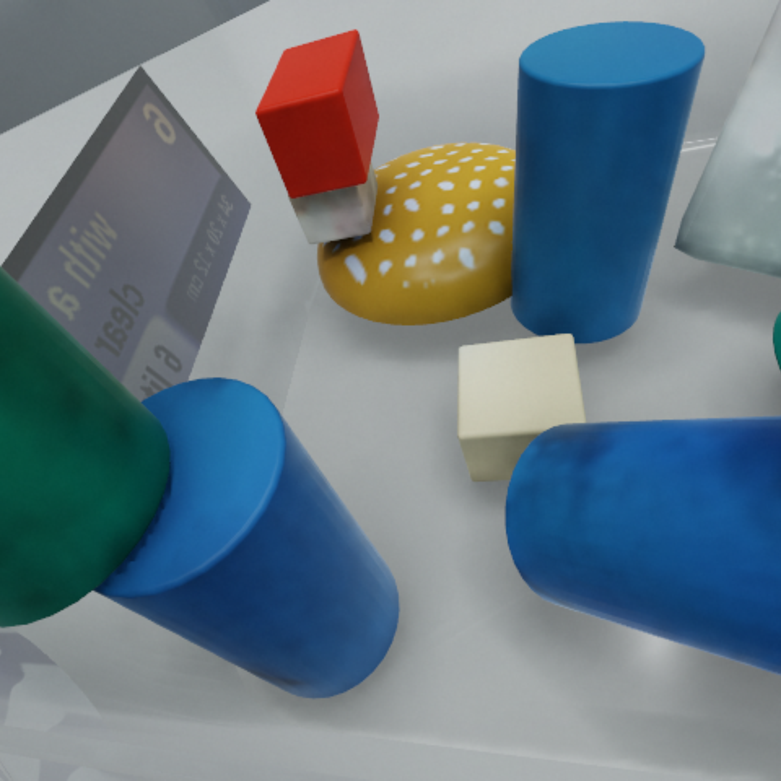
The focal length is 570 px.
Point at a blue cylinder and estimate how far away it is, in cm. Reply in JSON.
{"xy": [246, 544], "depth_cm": 6.0}
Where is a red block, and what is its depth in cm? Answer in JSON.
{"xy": [339, 117], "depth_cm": 11.0}
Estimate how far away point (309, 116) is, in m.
0.110
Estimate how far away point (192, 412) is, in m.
0.072
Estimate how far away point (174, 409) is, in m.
0.073
